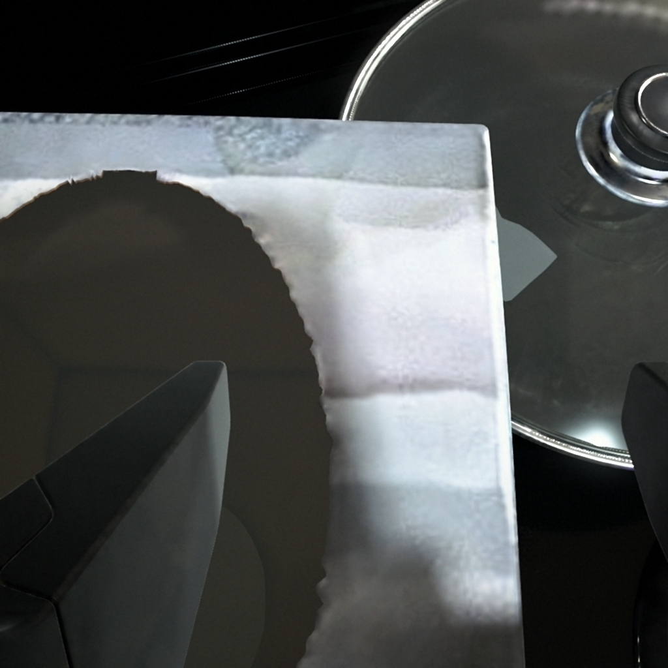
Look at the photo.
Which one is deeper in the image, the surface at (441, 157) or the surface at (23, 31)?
the surface at (23, 31)

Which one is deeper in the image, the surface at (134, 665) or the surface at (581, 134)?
the surface at (581, 134)

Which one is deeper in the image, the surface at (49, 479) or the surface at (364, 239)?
the surface at (364, 239)

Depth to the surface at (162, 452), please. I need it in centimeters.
7.4 cm

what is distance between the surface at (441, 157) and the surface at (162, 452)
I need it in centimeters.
6.9 cm

